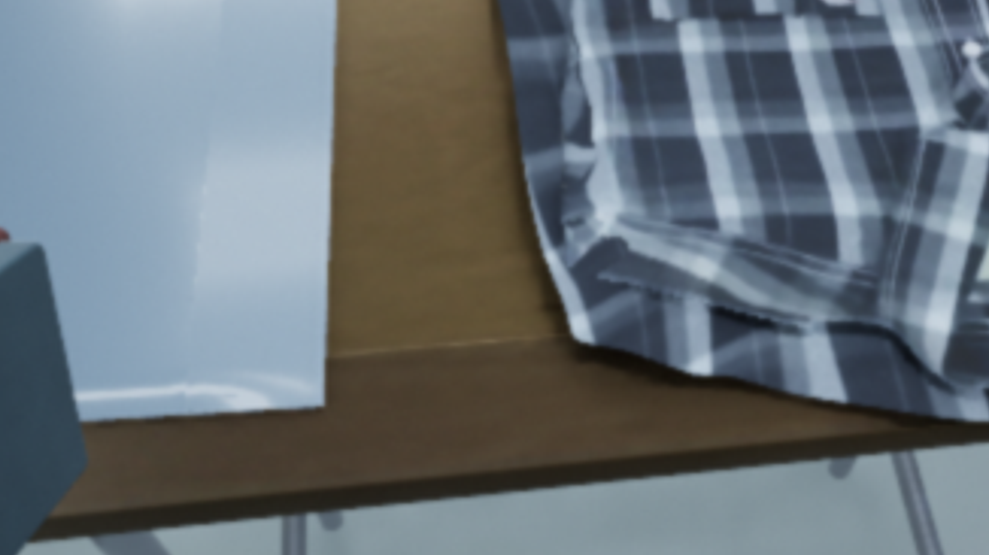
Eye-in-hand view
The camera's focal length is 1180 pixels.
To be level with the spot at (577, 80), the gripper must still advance 44 centimetres.
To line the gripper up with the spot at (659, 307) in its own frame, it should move 4 centimetres right and 12 centimetres down.
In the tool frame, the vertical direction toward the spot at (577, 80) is down.
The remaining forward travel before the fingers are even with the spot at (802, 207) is 39 centimetres.
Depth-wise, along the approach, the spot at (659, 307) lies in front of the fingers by 35 centimetres.
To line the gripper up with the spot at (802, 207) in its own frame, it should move 10 centimetres right and 9 centimetres down.
